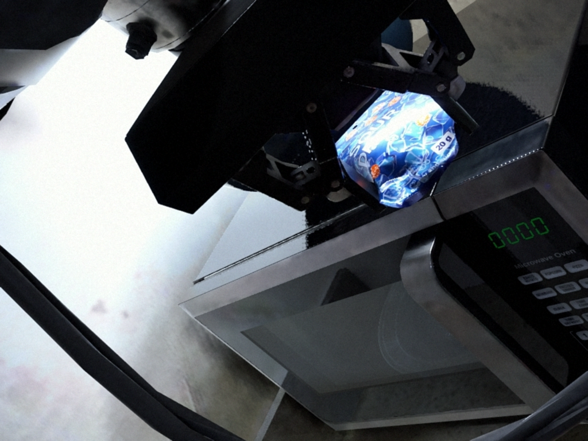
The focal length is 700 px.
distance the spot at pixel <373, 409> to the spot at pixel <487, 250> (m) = 0.322
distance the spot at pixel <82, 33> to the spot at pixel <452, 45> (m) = 0.213
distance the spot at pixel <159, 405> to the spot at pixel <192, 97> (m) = 0.114
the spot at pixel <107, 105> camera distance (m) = 0.832
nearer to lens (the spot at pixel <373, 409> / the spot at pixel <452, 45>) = spot at pixel <452, 45>
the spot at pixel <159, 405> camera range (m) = 0.190
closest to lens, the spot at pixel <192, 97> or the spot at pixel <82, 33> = spot at pixel <82, 33>
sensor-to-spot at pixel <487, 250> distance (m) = 0.487
